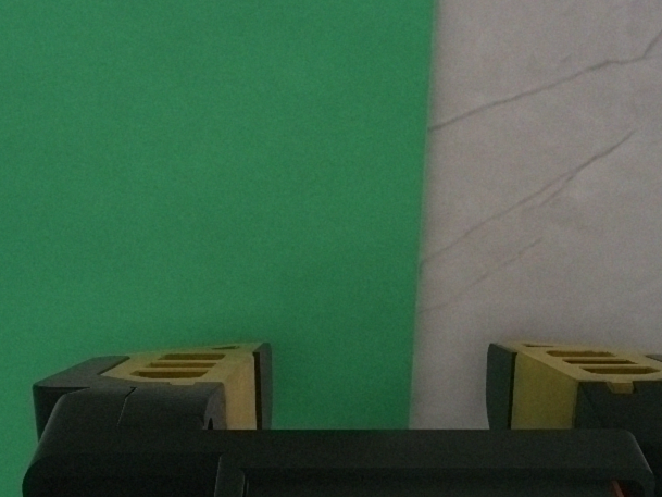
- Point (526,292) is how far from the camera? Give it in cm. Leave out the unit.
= 22.7
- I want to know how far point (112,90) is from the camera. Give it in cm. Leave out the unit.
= 20.1
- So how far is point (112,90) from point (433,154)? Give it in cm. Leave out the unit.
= 6.2
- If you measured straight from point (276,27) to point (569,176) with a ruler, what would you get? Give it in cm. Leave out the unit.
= 6.4
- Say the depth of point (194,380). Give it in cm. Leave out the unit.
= 15.3
